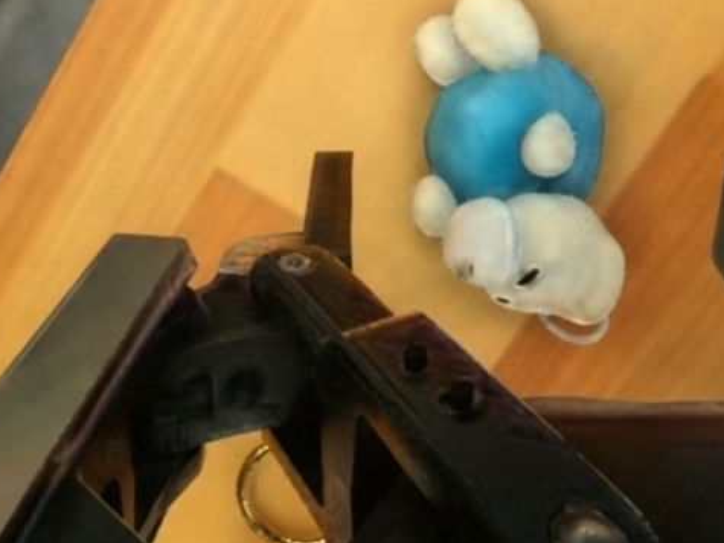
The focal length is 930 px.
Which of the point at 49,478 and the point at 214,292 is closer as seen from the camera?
the point at 49,478

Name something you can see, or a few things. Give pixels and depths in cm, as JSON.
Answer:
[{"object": "gold hook", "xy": [252, 456], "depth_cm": 26.0}]

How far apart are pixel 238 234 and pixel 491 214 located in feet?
0.245

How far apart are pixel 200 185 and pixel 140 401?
125mm

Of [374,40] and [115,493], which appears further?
[374,40]

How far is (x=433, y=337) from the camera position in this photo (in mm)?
99

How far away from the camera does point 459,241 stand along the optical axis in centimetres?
20.2

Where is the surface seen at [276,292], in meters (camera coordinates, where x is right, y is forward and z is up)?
(-0.010, 0.114, -0.002)

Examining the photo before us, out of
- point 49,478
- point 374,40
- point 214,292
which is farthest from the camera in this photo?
point 374,40

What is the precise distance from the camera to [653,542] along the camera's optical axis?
0.075 metres

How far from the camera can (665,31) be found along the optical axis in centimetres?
22.1

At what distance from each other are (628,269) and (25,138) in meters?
0.160

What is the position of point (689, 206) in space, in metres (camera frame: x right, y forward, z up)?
(0.084, 0.236, 0.017)

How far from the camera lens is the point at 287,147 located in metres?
0.234

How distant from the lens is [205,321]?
0.116 metres

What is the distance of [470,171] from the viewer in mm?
208

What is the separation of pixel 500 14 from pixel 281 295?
0.371 feet

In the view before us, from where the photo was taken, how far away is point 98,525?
0.270 feet
